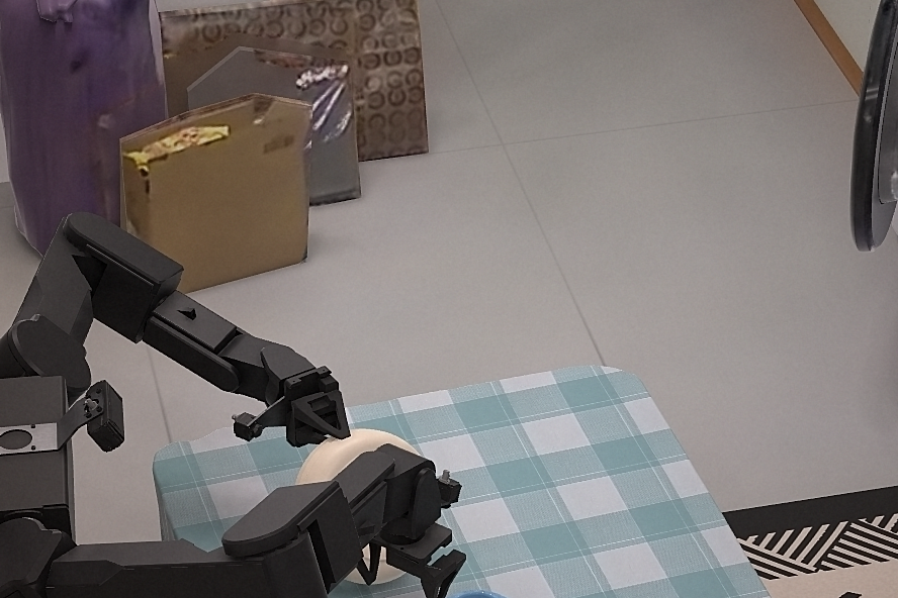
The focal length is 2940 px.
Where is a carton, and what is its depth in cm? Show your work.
Position in the image: (175, 183)
Edge pixels: (120, 220), (310, 168)
Apparent size = √((310 - 120)² + (220 - 168)²) = 197 px
Actual size ≈ 35.1 cm
Depth = focal length × actual size / apparent size = 2940 × 35.1 / 197 = 523.8 cm
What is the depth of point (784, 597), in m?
4.503
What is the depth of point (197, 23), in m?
5.388
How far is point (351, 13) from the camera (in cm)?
545.0
